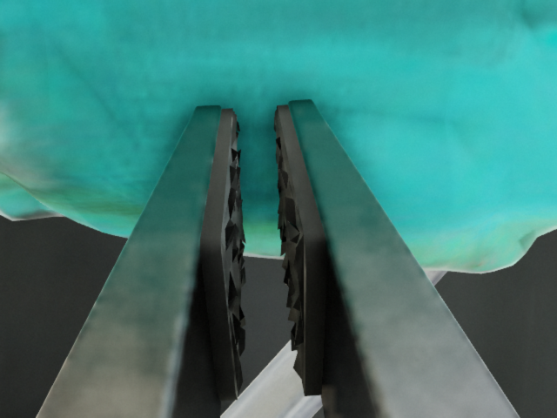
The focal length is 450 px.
- What's the distance to the point at (412,8) from the camera position?
A. 4.5 cm
B. 2.7 cm
C. 7.6 cm
D. 1.6 cm
- C
- Tell me the distance from the camera to the point at (534,198).
A. 4.5 cm
B. 9.3 cm
C. 6.4 cm
D. 3.1 cm
- B
- I want to know how far the point at (419,114) is from the camera.
A. 5.1 cm
B. 8.3 cm
- B
- Tell me the distance between the point at (550,198) and the point at (534,198).
- 0.3 cm
- The point at (550,198) is how far from the camera?
A. 5.9 cm
B. 9.3 cm
C. 14.5 cm
- B
- Quick check: how far is the point at (419,114) from the point at (412,8)?
A. 7.3 cm
B. 3.6 cm
C. 14.6 cm
D. 1.8 cm
- D
